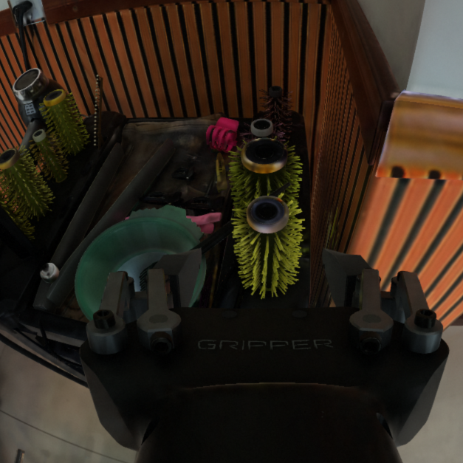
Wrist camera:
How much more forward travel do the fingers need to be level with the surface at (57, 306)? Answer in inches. 4.5 inches more.
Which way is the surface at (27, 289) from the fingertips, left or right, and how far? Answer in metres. Just about 0.253 metres left.
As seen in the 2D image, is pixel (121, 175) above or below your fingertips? In the 2D image, pixel (121, 175) is above the fingertips.
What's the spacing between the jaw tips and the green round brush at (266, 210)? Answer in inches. Looks like 2.6 inches.
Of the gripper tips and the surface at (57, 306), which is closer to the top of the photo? The gripper tips are nearer the top of the photo than the surface at (57, 306).
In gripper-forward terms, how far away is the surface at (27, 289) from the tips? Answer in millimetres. About 111 millimetres.
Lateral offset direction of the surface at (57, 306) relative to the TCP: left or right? That's left.
